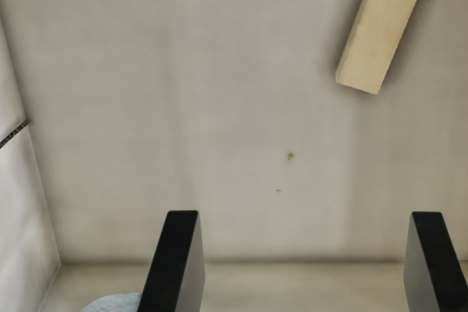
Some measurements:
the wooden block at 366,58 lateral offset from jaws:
1.5 in to the right.
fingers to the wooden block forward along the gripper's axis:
8.7 in.
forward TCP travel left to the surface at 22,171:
8.5 in.
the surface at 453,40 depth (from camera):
14.6 in.
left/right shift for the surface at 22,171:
6.6 in to the left.
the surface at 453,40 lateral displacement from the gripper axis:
3.5 in to the right.
